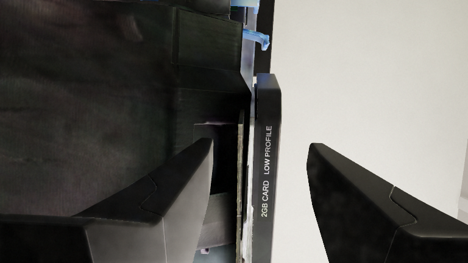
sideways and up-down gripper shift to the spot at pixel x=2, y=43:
left: 9.2 cm, up: 3.5 cm
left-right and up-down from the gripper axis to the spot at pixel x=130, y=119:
left: 4.7 cm, up: 1.0 cm
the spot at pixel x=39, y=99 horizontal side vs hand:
left
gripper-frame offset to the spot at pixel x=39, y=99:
left: 7.8 cm, up: 1.7 cm, forward: 0.6 cm
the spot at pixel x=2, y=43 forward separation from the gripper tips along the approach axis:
1.5 cm
